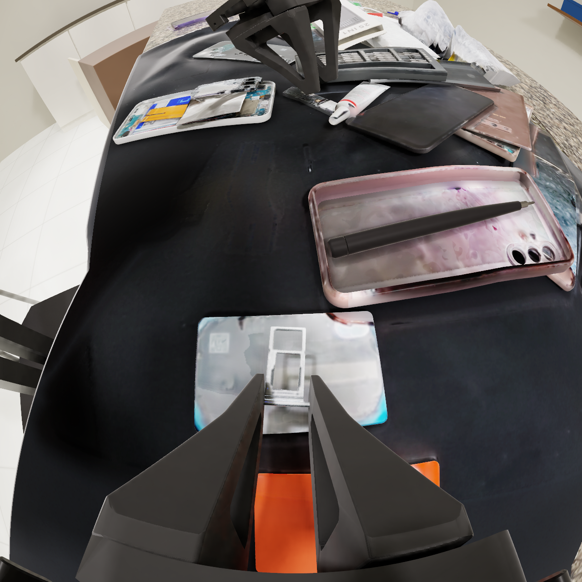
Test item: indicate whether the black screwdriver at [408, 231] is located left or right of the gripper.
right
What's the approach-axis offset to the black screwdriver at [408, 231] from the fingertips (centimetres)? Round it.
~6 centimetres
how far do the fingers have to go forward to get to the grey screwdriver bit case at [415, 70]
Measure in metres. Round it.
~0.21 metres
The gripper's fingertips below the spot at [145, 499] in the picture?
no
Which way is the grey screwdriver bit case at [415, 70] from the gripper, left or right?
right
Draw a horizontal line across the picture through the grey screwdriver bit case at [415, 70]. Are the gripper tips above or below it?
below
